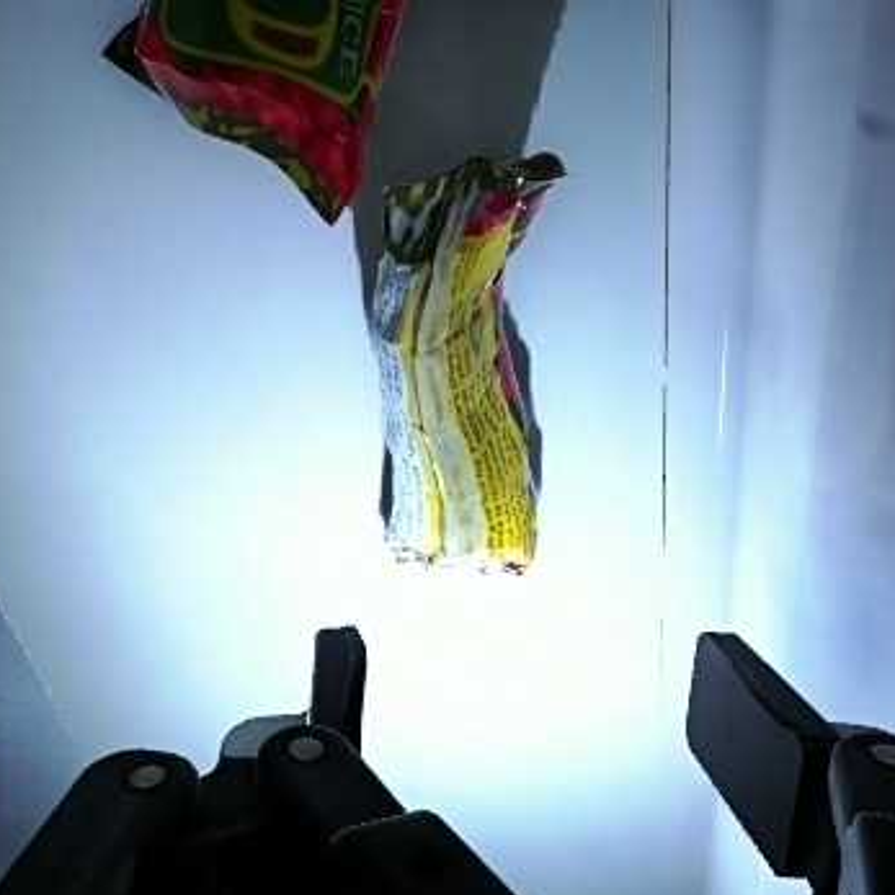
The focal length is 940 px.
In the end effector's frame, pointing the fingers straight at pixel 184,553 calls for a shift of 92 millimeters left and 51 millimeters down.
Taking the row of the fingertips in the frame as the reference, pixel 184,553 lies above it.
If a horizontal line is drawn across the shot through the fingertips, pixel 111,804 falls below it.
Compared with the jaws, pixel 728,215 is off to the right.
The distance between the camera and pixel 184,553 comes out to 384 millimeters.
